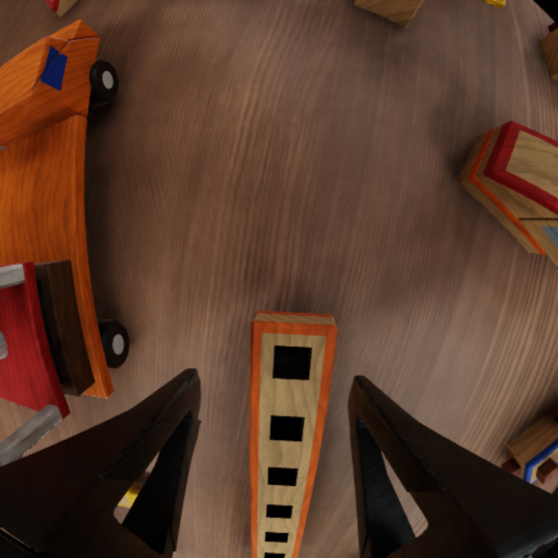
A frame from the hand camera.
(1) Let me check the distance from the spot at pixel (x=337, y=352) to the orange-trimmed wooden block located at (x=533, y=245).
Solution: About 118mm.
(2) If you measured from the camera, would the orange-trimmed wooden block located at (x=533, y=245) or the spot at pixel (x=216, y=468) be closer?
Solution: The orange-trimmed wooden block located at (x=533, y=245).
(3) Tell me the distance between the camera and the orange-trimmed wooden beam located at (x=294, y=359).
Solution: About 117mm.
